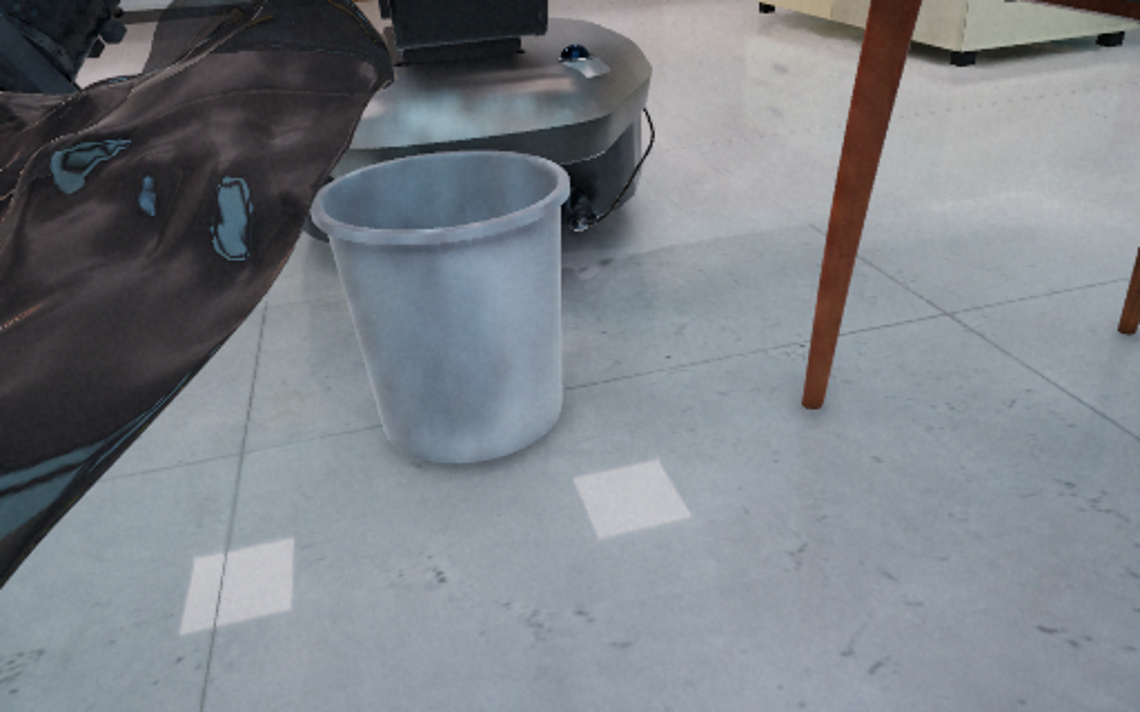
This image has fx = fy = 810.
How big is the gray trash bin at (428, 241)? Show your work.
Physical size ≈ 30.9 cm
Edge pixels: (439, 154), (439, 462)
Size in the image = 462 - 154 = 308 px
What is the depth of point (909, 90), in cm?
191.5
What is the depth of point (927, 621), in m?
0.567
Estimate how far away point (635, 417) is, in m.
0.810
